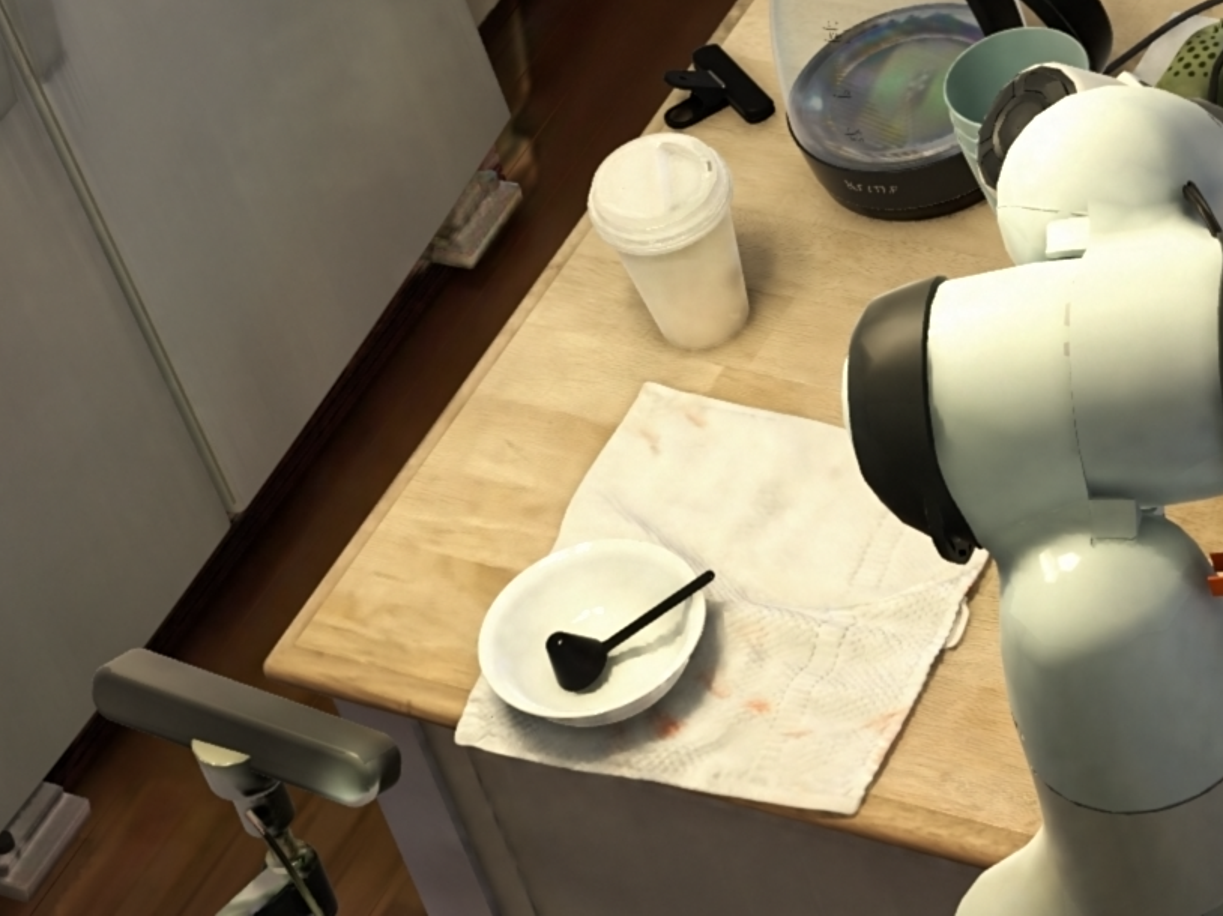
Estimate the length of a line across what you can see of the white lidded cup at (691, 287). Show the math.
Actual size: about 6.4 cm
Opposite edges: (646, 304), (742, 268)
Size in the image = sqrt((742 - 646)^2 + (304 - 268)^2) = 103 px
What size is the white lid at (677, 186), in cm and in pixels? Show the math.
Actual size: about 8.9 cm
Opposite edges: (590, 216), (728, 170)
Size in the image = sqrt((728 - 590)^2 + (216 - 170)^2) = 145 px
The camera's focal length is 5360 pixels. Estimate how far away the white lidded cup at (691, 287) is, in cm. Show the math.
Distance from the camera = focal length * actual size / size in the image = 5360 * 6.4 / 103 = 333.0 cm
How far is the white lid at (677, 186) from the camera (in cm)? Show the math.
Distance from the camera = focal length * actual size / size in the image = 5360 * 8.9 / 145 = 329.0 cm
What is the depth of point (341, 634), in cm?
325.5
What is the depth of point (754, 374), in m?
3.33
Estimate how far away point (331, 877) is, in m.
4.35
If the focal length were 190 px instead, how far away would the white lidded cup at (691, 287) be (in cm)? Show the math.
Distance from the camera = focal length * actual size / size in the image = 190 * 6.4 / 103 = 11.8 cm
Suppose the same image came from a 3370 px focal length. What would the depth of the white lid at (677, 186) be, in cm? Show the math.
Distance from the camera = focal length * actual size / size in the image = 3370 * 8.9 / 145 = 206.8 cm
